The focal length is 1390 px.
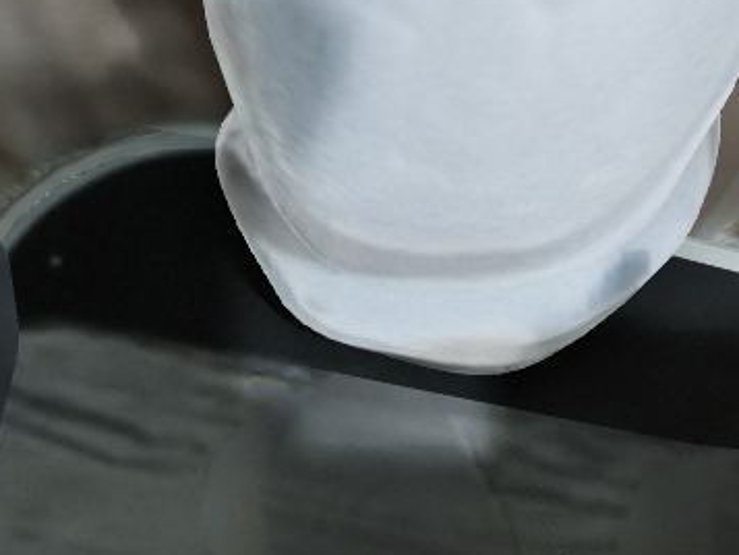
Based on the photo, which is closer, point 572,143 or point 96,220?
point 572,143

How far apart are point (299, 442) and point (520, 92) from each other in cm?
8.2

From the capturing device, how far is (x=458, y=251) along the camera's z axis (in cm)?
17.5

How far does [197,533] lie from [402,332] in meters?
0.046

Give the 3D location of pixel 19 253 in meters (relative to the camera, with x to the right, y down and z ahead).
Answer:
(-0.056, -0.004, 0.220)

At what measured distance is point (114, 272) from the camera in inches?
8.60

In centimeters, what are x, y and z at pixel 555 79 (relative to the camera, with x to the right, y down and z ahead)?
(1.9, -2.0, 14.5)

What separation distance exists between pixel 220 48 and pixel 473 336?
0.186ft

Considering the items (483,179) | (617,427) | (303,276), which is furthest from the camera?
(617,427)

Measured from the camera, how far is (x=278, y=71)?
0.148 metres

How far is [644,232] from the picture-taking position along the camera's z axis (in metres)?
0.188

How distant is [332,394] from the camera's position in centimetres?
21.1

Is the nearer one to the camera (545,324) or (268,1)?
(268,1)

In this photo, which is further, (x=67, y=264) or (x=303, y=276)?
(x=67, y=264)

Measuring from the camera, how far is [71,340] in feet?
0.703

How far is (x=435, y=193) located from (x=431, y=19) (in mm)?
31

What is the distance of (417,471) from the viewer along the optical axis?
207mm

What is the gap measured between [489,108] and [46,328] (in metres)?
0.097

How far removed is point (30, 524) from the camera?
0.676 ft

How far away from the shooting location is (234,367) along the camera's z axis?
21.3 centimetres

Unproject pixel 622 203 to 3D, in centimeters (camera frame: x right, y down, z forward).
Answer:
(3.2, -0.9, 17.6)

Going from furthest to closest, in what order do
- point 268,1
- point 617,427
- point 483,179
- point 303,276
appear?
1. point 617,427
2. point 303,276
3. point 483,179
4. point 268,1
